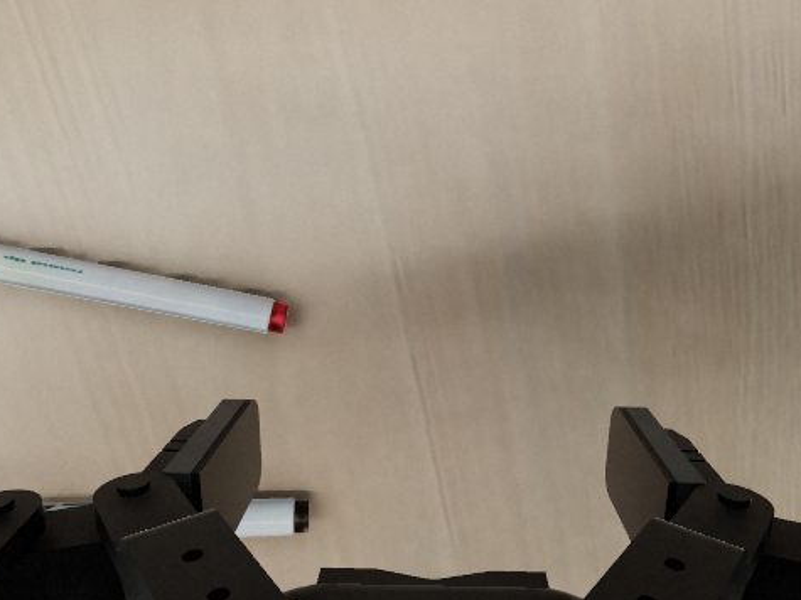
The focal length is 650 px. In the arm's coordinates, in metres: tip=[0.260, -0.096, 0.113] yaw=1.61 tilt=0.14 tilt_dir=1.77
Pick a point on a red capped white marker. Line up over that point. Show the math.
Red capped white marker: at (56, 280)
Going straight down, the gripper lands at: (395, 318)
Error right in the picture ≈ -0.121 m
Error up in the picture ≈ 0.019 m
Picture right, in the arm's axes = (cos(yaw), sin(yaw)) = (cos(1.61), sin(1.61)) = (-0.039, 0.999)
Picture up, in the arm's axes = (-sin(yaw), cos(yaw)) = (-0.999, -0.039)
Move = error right × picture right + error up × picture up = -0.121 × (-0.039, 0.999) + 0.019 × (-0.999, -0.039) = (-0.014, -0.122) m
Target = tip + move = (0.260, -0.096) + (-0.014, -0.122) = (0.246, -0.218) m
Length of the move = √((-0.014)² + (-0.122)²) = 0.123 m
Lined up before moving (within 0.02 m)? 0.123 ≥ 0.02, so no
